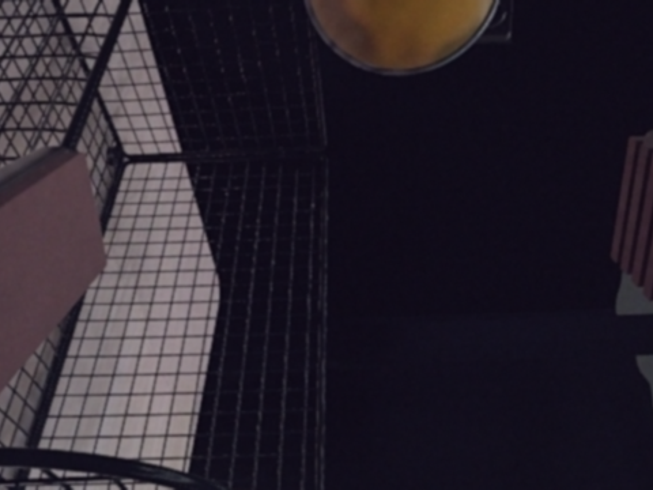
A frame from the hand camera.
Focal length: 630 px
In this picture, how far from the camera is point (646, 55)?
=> roughly 145 cm
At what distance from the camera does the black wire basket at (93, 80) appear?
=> roughly 21 cm
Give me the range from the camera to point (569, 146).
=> roughly 166 cm
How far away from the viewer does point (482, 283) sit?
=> roughly 202 cm
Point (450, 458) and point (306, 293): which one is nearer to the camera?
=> point (450, 458)
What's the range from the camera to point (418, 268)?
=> roughly 200 cm
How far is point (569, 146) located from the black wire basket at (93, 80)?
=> roughly 164 cm
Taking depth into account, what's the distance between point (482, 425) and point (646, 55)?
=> roughly 106 cm
